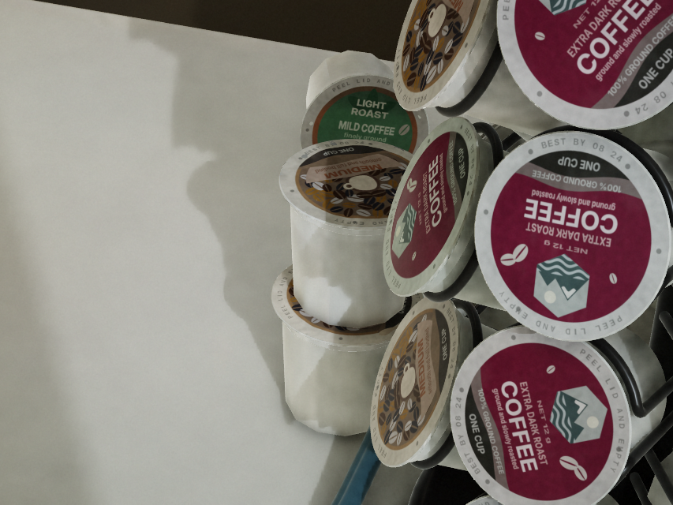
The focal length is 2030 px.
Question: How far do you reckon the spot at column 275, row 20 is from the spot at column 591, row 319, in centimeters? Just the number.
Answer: 220.9

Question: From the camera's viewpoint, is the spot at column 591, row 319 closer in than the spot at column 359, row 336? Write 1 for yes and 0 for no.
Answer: 1

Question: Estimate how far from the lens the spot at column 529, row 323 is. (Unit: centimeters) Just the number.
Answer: 48.7

